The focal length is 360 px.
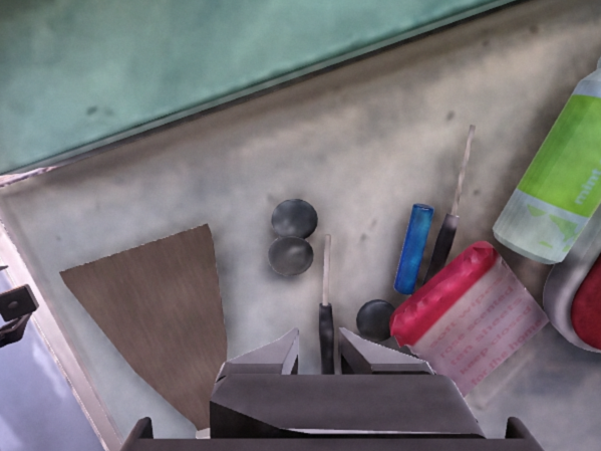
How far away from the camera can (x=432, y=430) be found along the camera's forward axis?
0.286 ft

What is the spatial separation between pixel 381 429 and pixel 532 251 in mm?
101

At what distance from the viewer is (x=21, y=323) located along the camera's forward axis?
2.030ft

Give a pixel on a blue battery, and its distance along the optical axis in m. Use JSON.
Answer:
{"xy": [410, 265], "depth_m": 0.168}

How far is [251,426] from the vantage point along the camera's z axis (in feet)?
0.317

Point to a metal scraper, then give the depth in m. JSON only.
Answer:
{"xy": [161, 305], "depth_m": 0.178}

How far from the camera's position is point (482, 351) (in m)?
0.185

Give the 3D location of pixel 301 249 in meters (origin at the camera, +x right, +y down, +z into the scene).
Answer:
(0.001, 0.011, 0.173)

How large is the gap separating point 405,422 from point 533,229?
3.90 inches

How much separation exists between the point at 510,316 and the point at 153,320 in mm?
176

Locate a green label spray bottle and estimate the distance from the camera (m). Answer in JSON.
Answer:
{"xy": [580, 186], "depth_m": 0.138}

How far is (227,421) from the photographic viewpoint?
9.9 cm

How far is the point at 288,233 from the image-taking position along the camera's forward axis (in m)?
0.172

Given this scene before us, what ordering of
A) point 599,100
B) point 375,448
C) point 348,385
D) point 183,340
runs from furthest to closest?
point 183,340 > point 599,100 > point 348,385 > point 375,448

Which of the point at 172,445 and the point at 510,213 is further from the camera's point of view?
the point at 510,213

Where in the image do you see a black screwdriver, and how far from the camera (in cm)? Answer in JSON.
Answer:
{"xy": [323, 320], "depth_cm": 18.1}

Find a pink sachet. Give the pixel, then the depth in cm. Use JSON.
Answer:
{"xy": [458, 339], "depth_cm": 17.6}

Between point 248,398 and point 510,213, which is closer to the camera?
point 248,398

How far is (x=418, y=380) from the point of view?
10.4 centimetres

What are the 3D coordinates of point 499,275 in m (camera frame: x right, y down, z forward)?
(0.090, 0.023, 0.163)

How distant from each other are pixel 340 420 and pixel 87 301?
14.2 centimetres

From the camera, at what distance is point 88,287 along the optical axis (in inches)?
6.96
